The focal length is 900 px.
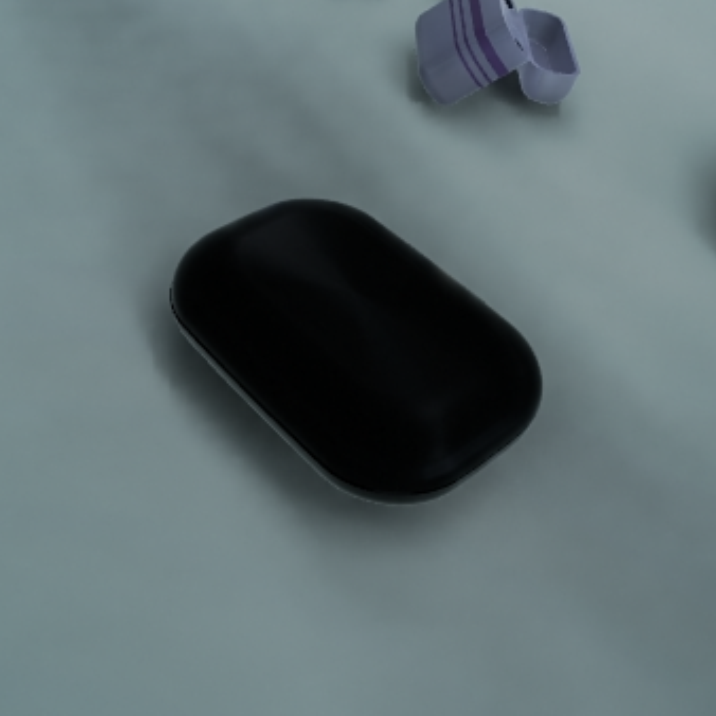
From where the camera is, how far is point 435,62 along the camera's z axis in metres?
0.30

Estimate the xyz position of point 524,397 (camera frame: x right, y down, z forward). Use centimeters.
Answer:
(3.6, 0.8, 19.2)

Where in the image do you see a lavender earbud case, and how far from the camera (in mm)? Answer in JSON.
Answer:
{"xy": [492, 43], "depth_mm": 292}

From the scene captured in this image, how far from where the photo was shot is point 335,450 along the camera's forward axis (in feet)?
0.60

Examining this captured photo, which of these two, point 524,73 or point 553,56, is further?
point 553,56

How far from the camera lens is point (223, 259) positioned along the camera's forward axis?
211mm

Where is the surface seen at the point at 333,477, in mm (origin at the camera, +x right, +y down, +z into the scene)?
(-5, 25, 185)

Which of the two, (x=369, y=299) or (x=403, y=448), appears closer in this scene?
(x=403, y=448)

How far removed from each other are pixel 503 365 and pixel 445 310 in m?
0.02

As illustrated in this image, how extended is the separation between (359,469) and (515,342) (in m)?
0.05

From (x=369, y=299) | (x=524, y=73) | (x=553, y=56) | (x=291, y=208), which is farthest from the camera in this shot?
(x=553, y=56)

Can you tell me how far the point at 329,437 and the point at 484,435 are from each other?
3.2 cm

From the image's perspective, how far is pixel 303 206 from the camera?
22.7cm

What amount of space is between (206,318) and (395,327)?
0.141ft

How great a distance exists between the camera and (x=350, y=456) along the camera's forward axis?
181 millimetres

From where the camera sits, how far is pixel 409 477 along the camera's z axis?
18.0cm

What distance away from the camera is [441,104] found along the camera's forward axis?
1.019 feet

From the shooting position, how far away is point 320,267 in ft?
0.68
